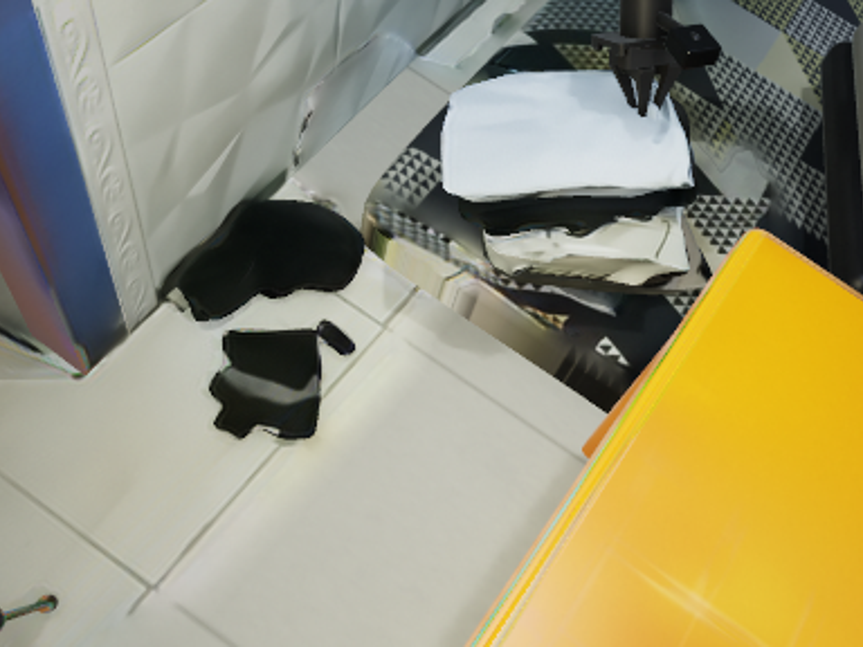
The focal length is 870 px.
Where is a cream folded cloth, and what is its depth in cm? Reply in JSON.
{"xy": [655, 252], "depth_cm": 98.8}
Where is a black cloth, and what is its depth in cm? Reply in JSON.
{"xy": [544, 216], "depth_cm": 96.3}
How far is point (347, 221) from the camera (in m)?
1.16
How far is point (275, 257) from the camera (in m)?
1.07
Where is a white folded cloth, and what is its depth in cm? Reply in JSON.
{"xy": [569, 113], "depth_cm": 97.5}
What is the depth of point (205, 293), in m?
1.03
